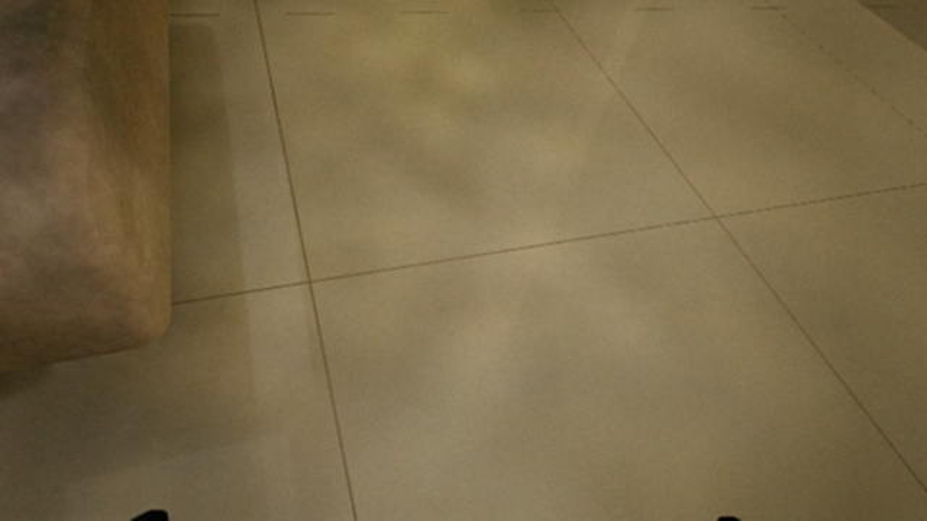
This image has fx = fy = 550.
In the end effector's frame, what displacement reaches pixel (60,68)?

left by 185 mm, up by 89 mm, forward by 193 mm

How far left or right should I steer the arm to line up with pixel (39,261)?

left by 199 mm

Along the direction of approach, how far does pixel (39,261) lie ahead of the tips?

172 mm

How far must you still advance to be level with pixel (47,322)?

196 mm

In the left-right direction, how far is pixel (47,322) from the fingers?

left by 222 mm

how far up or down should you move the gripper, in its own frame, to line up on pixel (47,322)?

down by 41 mm

